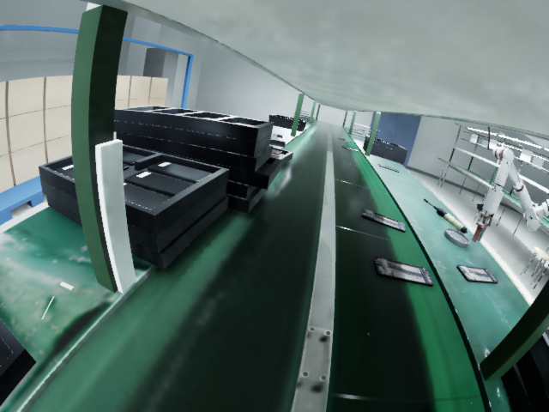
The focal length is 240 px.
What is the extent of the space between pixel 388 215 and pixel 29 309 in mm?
1066

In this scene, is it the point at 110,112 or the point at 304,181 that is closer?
the point at 110,112

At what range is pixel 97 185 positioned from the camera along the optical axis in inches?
9.75

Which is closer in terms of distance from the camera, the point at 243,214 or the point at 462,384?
the point at 462,384

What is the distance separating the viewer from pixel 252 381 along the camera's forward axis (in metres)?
0.26

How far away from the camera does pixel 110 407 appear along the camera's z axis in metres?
0.17

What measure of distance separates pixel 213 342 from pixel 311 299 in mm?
192

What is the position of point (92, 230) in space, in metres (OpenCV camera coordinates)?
(-0.250, 0.034, 0.269)

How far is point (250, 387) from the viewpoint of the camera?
0.25m

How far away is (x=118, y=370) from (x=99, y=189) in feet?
0.77

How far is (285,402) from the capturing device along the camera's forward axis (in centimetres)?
23.8

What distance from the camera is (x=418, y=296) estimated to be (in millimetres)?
465

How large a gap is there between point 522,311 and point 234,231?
0.88m

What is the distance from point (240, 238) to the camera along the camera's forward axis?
566 millimetres

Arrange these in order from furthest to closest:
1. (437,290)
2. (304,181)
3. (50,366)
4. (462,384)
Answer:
(304,181)
(437,290)
(462,384)
(50,366)

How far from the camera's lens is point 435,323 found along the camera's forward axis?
390mm

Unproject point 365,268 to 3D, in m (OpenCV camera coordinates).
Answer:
(0.217, 0.148, 0.541)

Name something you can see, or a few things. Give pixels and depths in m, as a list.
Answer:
- round grey tray [449,235]: 0.736 m
